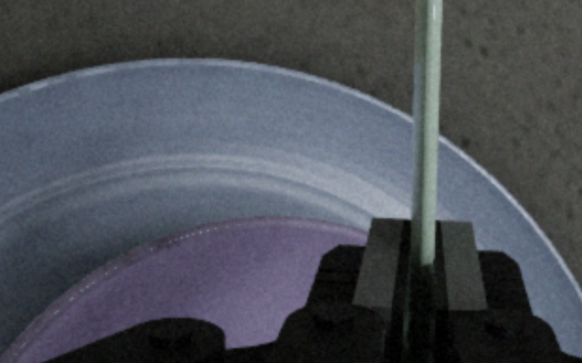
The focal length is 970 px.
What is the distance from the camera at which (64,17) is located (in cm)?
26.9

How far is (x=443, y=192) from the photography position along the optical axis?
28.4 cm

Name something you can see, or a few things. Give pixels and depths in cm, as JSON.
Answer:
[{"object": "light green spoon", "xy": [426, 132], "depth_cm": 13.2}]

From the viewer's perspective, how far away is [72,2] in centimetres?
27.1

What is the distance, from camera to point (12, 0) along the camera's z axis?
0.265 meters

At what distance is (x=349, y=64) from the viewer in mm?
298

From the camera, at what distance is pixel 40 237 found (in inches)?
9.79

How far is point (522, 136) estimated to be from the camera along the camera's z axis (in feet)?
1.040

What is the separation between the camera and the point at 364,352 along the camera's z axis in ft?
0.359
